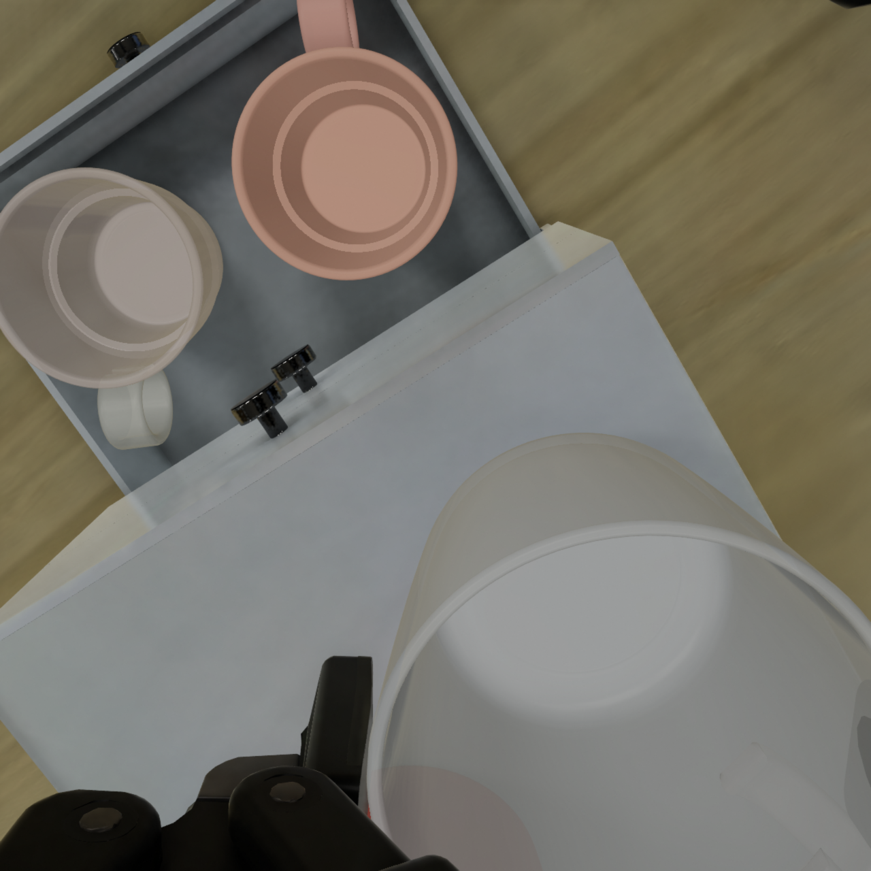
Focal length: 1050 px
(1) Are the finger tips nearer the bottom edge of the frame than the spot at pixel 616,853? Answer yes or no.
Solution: No
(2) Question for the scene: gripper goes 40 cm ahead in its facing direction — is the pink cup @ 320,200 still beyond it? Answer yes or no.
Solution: No
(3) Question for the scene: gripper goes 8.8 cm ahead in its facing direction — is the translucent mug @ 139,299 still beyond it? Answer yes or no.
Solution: Yes
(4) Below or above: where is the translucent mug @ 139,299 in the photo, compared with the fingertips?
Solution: Above
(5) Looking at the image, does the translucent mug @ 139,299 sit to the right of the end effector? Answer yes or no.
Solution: No
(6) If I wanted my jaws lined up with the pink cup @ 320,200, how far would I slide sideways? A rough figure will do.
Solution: 7 cm to the left
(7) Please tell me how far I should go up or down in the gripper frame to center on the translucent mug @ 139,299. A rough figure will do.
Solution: 5 cm up
